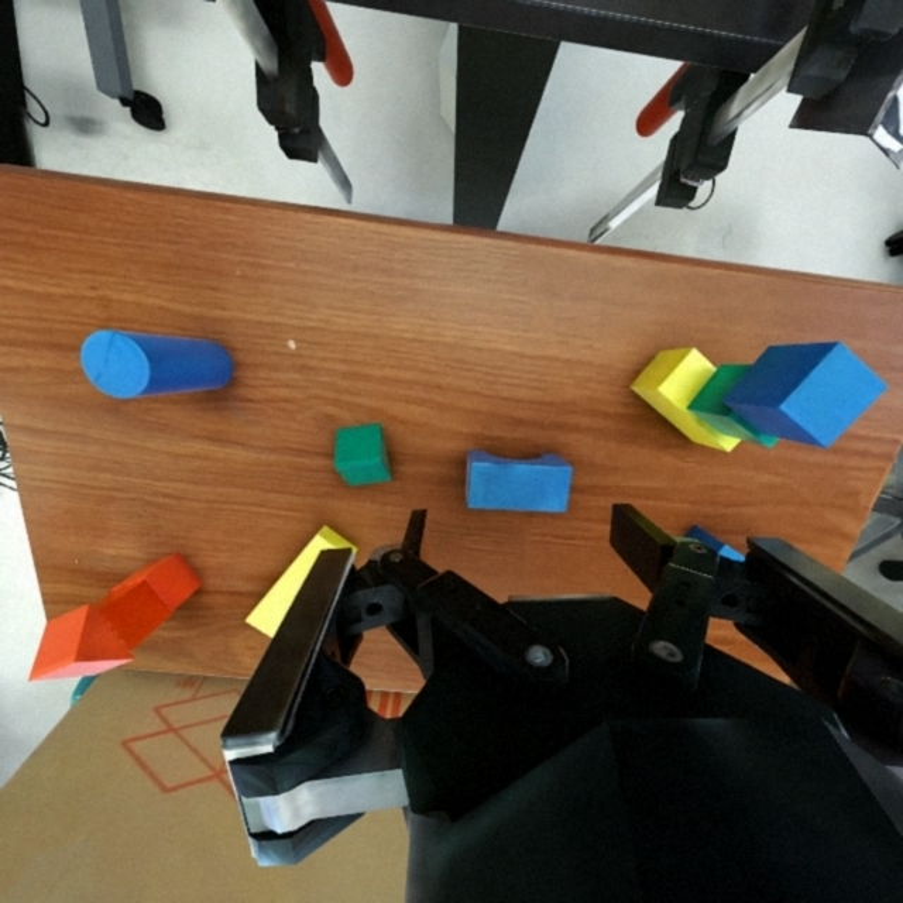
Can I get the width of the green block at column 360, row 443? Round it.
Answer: The green block at column 360, row 443: about 3 centimeters.
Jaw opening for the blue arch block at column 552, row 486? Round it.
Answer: It's about 3 centimeters across.
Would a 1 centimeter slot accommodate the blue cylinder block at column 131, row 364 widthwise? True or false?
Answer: false
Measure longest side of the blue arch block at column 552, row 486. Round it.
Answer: About 6 centimeters, I think.
